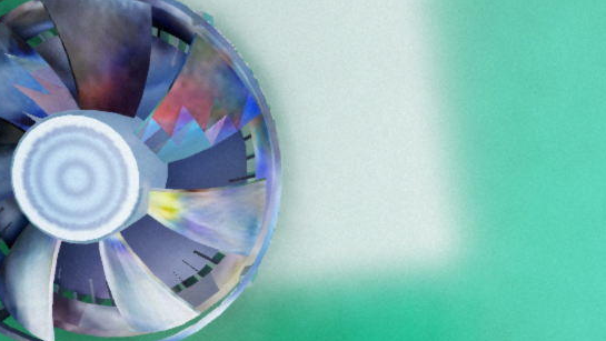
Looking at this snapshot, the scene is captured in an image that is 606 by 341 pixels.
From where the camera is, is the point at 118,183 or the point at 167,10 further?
the point at 167,10

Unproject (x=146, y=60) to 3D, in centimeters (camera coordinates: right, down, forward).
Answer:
(-3.9, -2.7, 24.0)

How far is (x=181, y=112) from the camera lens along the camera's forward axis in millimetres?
229

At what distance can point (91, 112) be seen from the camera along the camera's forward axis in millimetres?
221

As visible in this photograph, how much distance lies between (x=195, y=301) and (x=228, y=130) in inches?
1.86

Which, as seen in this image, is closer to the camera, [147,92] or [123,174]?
[123,174]

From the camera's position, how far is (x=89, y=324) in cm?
25.2

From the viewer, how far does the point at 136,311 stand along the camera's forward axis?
0.791ft

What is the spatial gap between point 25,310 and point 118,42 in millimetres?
70

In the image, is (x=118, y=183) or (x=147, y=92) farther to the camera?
(x=147, y=92)

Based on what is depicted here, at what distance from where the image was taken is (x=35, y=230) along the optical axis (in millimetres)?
241

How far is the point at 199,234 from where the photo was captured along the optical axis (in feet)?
0.79

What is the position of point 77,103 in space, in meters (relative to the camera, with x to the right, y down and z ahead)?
(-0.058, -0.017, 0.251)

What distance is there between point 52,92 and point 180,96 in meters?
0.04

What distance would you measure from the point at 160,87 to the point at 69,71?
24 millimetres

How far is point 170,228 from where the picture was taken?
0.24 m

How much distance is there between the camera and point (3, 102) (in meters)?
0.23

